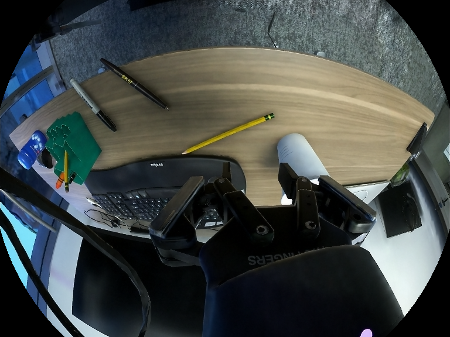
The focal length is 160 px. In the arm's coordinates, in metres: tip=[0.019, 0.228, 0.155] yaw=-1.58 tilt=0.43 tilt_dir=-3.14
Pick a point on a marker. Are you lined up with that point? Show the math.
Marker: at (85, 95)
Spot straight below the gripper: (246, 116)
Gap right in the picture ≈ -0.262 m
Gap up in the picture ≈ 0.079 m
Picture right, in the arm's axes = (cos(yaw), sin(yaw)) = (cos(-1.58), sin(-1.58)) = (-0.009, -1.000)
Picture up, in the arm's axes = (-sin(yaw), cos(yaw)) = (1.000, -0.009)
Move = gap right · picture right + gap up · picture up = -0.262 · (-0.009, -1.000) + 0.079 · (1.000, -0.009) = (0.081, 0.261) m
Goal = tip + move = (0.019, 0.228) + (0.081, 0.261) = (0.100, 0.489) m
Length of the move = √(0.081² + 0.261²) = 0.273 m
Lined up (within 0.02 m)? 0.273 ≥ 0.02, so no
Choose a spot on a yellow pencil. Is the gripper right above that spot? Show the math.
Yellow pencil: at (225, 134)
Spot straight below the gripper: (246, 116)
Gap right in the picture ≈ -0.032 m
Gap up in the picture ≈ -0.030 m
Picture right, in the arm's axes = (cos(yaw), sin(yaw)) = (cos(-1.58), sin(-1.58)) = (-0.009, -1.000)
Picture up, in the arm's axes = (-sin(yaw), cos(yaw)) = (1.000, -0.009)
Move = gap right · picture right + gap up · picture up = -0.032 · (-0.009, -1.000) + (-0.030) · (1.000, -0.009) = (-0.030, 0.032) m
Goal = tip + move = (0.019, 0.228) + (-0.030, 0.032) = (-0.011, 0.260) m
Length of the move = √((-0.030)² + 0.032²) = 0.044 m
Lined up (within 0.02 m)? 0.044 ≥ 0.02, so no
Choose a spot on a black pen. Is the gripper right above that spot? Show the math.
Black pen: at (132, 81)
Spot straight below the gripper: (246, 116)
Gap right in the picture ≈ -0.159 m
Gap up in the picture ≈ 0.077 m
Picture right, in the arm's axes = (cos(yaw), sin(yaw)) = (cos(-1.58), sin(-1.58)) = (-0.009, -1.000)
Picture up, in the arm's axes = (-sin(yaw), cos(yaw)) = (1.000, -0.009)
Move = gap right · picture right + gap up · picture up = -0.159 · (-0.009, -1.000) + 0.077 · (1.000, -0.009) = (0.078, 0.158) m
Goal = tip + move = (0.019, 0.228) + (0.078, 0.158) = (0.097, 0.386) m
Length of the move = √(0.078² + 0.158²) = 0.176 m
Lined up (within 0.02 m)? 0.176 ≥ 0.02, so no
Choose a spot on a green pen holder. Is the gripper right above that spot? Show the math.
Green pen holder: at (82, 141)
Spot straight below the gripper: (246, 116)
Gap right in the picture ≈ -0.308 m
Gap up in the picture ≈ -0.002 m
Picture right, in the arm's axes = (cos(yaw), sin(yaw)) = (cos(-1.58), sin(-1.58)) = (-0.009, -1.000)
Picture up, in the arm's axes = (-sin(yaw), cos(yaw)) = (1.000, -0.009)
Move = gap right · picture right + gap up · picture up = -0.308 · (-0.009, -1.000) + (-0.002) · (1.000, -0.009) = (0.001, 0.308) m
Goal = tip + move = (0.019, 0.228) + (0.001, 0.308) = (0.020, 0.536) m
Length of the move = √(0.001² + 0.308²) = 0.308 m
Lined up (within 0.02 m)? 0.308 ≥ 0.02, so no
